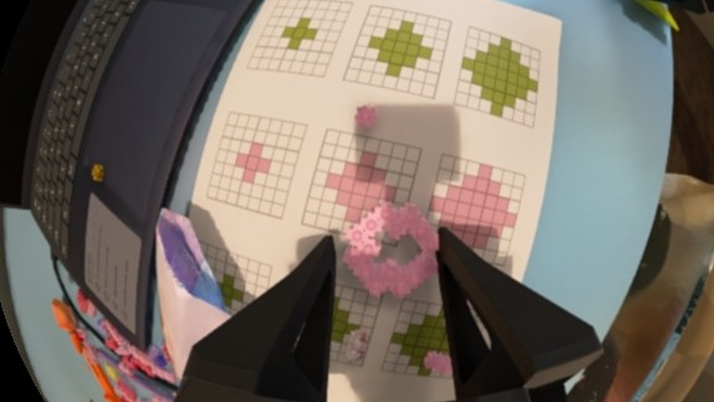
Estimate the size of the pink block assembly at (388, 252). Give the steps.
Actual span ≈ 3.7 cm
Endpoints: (358, 276), (428, 222)
Apparent span = √((428 − 358)² + (276 − 222)²) = 88 px
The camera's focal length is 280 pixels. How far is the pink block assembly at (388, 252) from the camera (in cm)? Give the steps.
Distance = focal length × actual span ÷ apparent span = 280 × 3.7 ÷ 88 = 11.8 cm
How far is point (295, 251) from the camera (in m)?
0.123
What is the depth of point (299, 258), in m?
0.123
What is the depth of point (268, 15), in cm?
12.0
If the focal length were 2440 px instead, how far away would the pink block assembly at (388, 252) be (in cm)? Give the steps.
Distance = focal length × actual span ÷ apparent span = 2440 × 3.7 ÷ 88 = 102.6 cm
